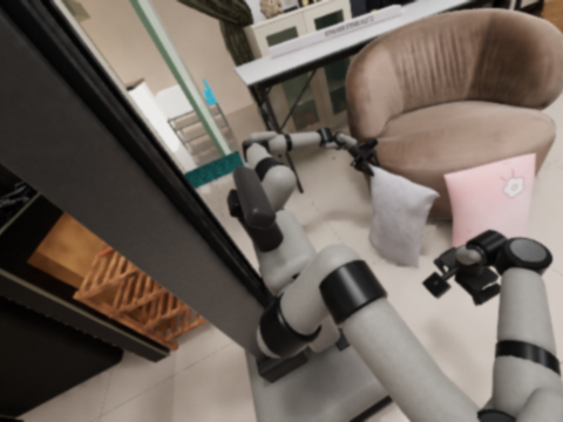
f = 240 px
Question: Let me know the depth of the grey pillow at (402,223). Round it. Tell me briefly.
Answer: 83 cm.

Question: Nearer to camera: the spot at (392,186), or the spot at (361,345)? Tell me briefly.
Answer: The spot at (361,345) is nearer the lens.

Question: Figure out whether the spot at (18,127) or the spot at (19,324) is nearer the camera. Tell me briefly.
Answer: The spot at (18,127) is closer to the camera.

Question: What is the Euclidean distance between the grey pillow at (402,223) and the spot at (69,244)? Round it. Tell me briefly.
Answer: Estimated: 122 cm.

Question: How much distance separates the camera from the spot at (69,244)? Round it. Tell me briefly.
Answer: 100 cm, roughly.

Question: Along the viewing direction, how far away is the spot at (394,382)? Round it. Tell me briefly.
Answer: It's 25 cm away.

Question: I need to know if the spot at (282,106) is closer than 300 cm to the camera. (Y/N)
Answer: Y

